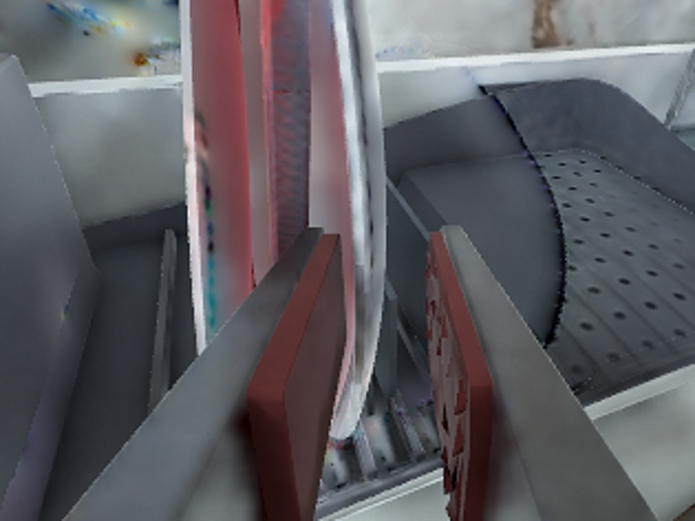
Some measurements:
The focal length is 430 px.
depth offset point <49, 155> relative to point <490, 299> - 0.192 m.
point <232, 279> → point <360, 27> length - 0.053 m.
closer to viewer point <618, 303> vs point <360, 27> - Point <360, 27>.
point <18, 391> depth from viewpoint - 0.172 m.
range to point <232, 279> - 0.091 m.
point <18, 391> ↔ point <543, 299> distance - 0.215 m.
